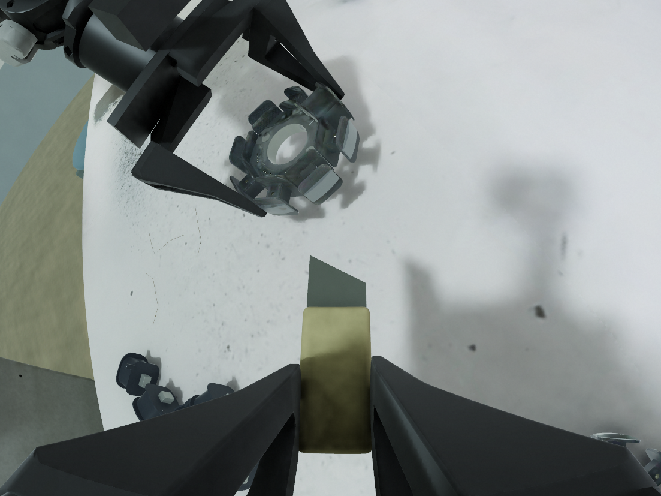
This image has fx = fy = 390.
(1) How far away is the dark grey ring at pixel x=325, y=139 from the hand's fingertips? Use m.
Solution: 0.153 m
